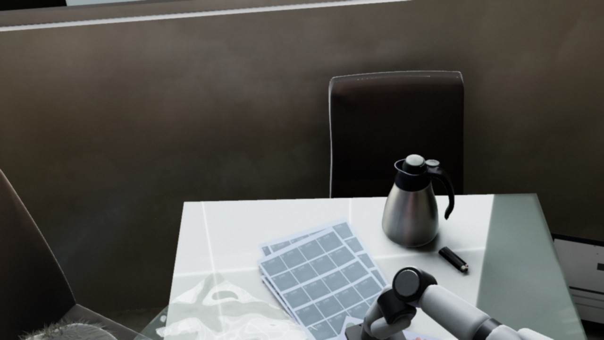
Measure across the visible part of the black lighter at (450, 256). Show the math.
True span ≈ 8.0 cm
Edge pixels: (440, 248), (467, 270)
Span in pixels = sqrt((467 - 440)^2 + (270 - 248)^2) = 35 px
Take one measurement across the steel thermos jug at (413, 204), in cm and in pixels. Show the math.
True span ≈ 15.1 cm
Edge pixels: (387, 198), (450, 213)
Span in pixels = sqrt((450 - 387)^2 + (213 - 198)^2) = 65 px
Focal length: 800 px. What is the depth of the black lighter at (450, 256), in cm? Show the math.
Distance from the camera = focal length * true span / span in pixels = 800 * 8.0 / 35 = 182.9 cm
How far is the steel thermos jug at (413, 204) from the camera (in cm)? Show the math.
Distance from the camera = focal length * true span / span in pixels = 800 * 15.1 / 65 = 185.8 cm
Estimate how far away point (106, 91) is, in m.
2.143
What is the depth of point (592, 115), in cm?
234.4
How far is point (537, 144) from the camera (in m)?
2.400
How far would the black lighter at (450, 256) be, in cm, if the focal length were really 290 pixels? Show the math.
Distance from the camera = focal length * true span / span in pixels = 290 * 8.0 / 35 = 66.3 cm
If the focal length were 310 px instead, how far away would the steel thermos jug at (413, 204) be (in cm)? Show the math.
Distance from the camera = focal length * true span / span in pixels = 310 * 15.1 / 65 = 72.0 cm
